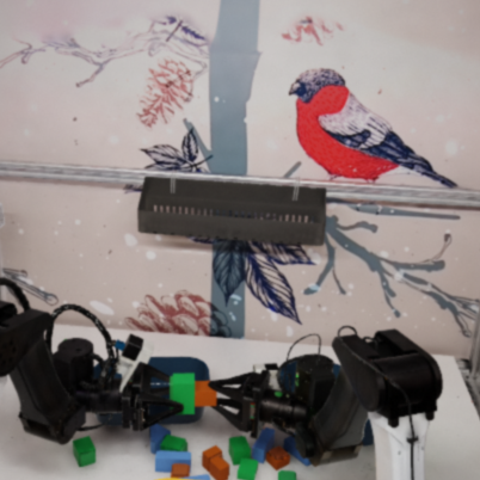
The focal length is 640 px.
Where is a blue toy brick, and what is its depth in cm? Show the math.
Location: (162, 465)
Endpoints: (155, 461), (190, 461)
Size in the image = 190 - 155 = 35 px
True size ≈ 6.4 cm
Depth = focal length × true size / size in the image = 640 × 6.4 / 35 = 117.0 cm
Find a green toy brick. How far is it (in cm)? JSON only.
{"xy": [85, 450], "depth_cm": 116.9}
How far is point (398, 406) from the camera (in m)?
0.780
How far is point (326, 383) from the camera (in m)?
1.013
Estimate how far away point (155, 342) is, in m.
1.578
